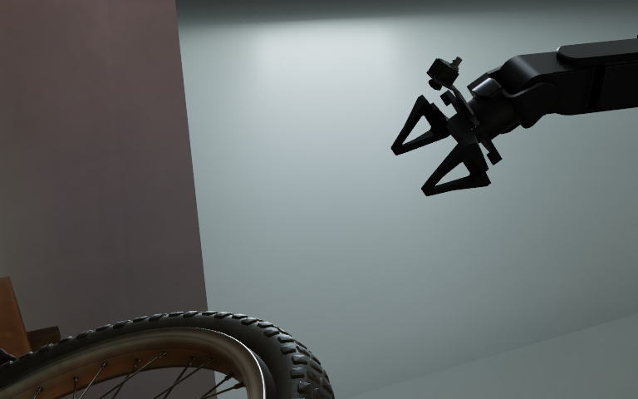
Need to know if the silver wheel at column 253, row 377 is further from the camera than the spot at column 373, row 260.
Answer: No.
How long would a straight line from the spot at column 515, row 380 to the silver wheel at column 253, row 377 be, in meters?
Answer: I'd say 1.63 m.
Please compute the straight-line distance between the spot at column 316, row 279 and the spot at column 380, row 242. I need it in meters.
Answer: Straight line: 0.28 m.
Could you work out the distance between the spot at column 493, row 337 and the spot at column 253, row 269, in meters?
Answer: It comes to 0.73 m.
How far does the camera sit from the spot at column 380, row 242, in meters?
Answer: Approximately 2.95 m.
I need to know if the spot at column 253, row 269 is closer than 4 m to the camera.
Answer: Yes.
